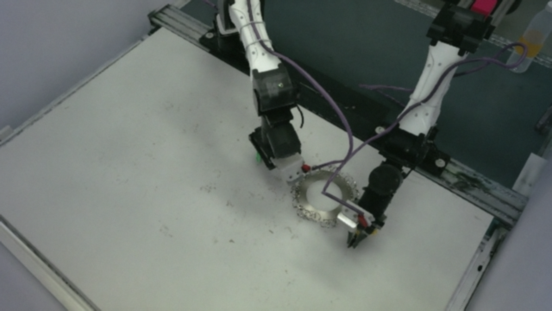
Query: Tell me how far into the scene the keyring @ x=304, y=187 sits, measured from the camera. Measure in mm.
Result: 1082
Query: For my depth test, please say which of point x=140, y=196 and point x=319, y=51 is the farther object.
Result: point x=319, y=51
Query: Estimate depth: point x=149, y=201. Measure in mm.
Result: 1068
